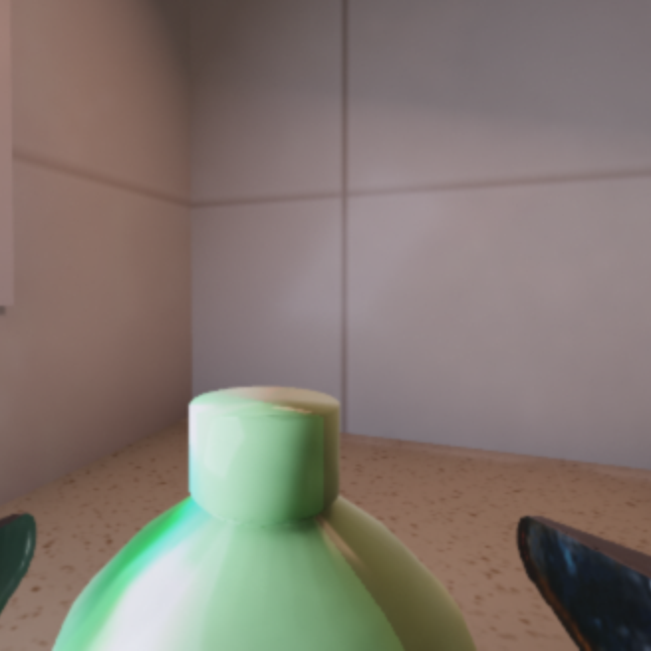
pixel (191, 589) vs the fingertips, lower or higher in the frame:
Lower
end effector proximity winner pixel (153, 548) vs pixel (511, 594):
Pixel (153, 548)
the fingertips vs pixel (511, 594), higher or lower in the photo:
Higher
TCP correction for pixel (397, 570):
Right by 0.024 m, then down by 0.019 m
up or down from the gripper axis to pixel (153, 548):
Down
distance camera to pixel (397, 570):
0.094 m
